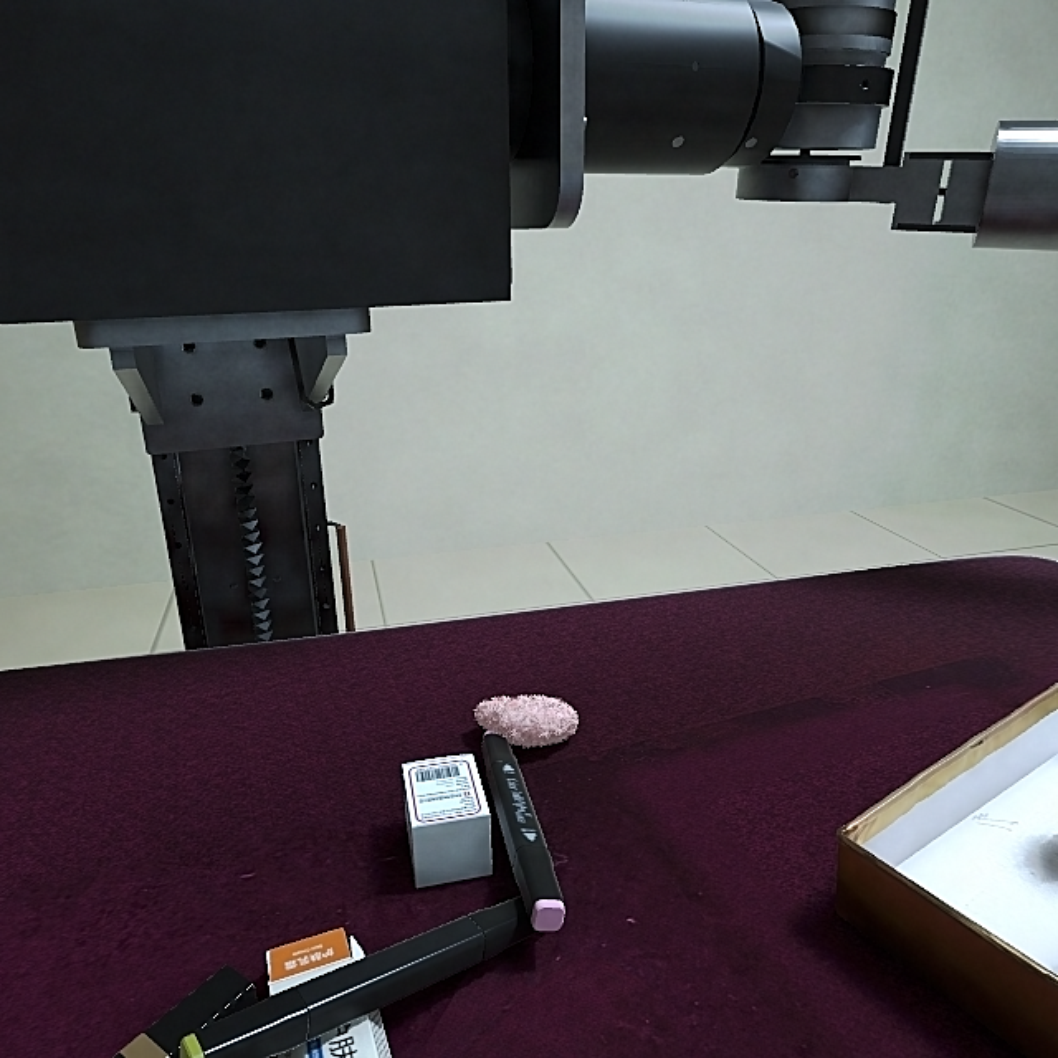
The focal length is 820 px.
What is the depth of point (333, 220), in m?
0.454
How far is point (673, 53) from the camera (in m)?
0.516
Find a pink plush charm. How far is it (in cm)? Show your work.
Pixel: (556, 724)
Endpoints: (478, 721), (578, 721)
Apparent size = 578 − 478 = 100 px
Actual size ≈ 5.6 cm
Distance = focal length × actual size ÷ apparent size = 820 × 5.6 ÷ 100 = 45.9 cm
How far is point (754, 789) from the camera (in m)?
0.429
